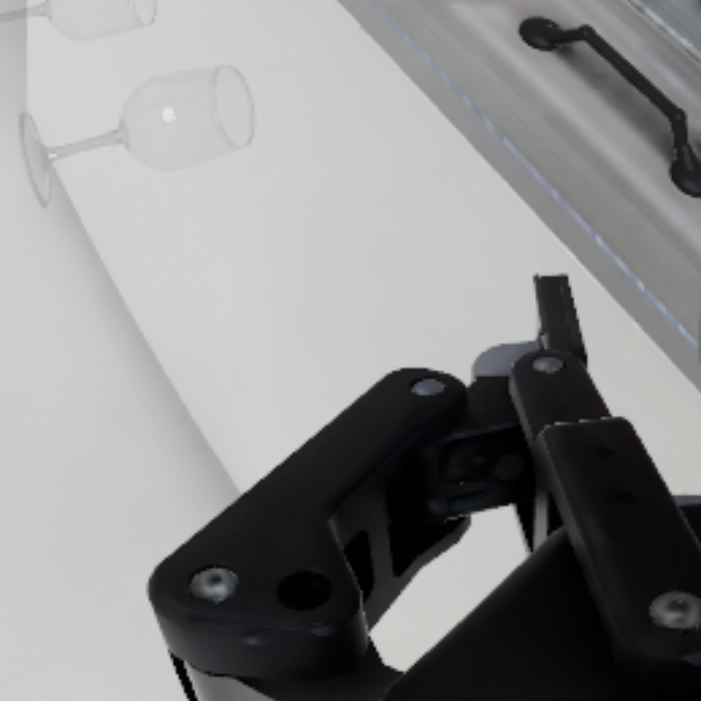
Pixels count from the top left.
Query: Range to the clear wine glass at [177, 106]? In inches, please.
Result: 17.1 in from the camera.
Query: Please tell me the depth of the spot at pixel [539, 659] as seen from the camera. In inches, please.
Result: 3.0 in from the camera.
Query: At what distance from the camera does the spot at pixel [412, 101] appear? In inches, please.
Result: It's 13.7 in away.
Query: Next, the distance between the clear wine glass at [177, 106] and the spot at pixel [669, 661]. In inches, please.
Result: Somewhere around 16.5 in.
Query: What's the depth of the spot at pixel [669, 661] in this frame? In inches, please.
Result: Depth: 2.6 in.
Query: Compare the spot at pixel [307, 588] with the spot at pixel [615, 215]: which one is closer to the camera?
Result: The spot at pixel [307, 588] sits closer.
